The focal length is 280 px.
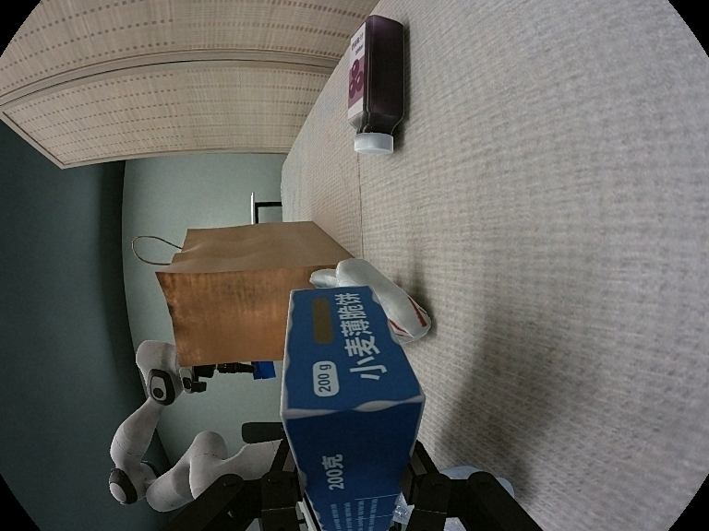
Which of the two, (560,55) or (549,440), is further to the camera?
(549,440)

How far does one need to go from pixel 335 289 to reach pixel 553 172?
147mm

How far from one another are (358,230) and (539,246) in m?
0.275

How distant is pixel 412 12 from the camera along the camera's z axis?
21.7cm

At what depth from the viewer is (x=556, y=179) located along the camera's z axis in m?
0.130

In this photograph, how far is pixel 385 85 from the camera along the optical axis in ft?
0.791

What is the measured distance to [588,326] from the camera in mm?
115

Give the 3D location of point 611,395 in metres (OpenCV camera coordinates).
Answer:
(0.139, 0.070, 0.096)

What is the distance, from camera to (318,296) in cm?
15.5

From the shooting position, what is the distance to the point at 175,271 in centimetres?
30.9

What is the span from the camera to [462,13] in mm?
159

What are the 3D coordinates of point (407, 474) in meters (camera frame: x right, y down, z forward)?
(0.023, 0.091, 0.099)

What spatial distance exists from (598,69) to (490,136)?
9.4cm

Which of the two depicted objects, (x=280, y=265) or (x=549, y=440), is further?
(x=280, y=265)

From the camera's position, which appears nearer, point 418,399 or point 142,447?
point 418,399

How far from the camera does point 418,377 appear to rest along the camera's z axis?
0.904 ft

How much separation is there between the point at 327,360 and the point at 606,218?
0.499ft

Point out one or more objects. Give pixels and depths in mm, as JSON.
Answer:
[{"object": "brown paper bag", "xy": [257, 277], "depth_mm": 343}, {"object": "dark purple bottle", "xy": [374, 39], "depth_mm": 224}]
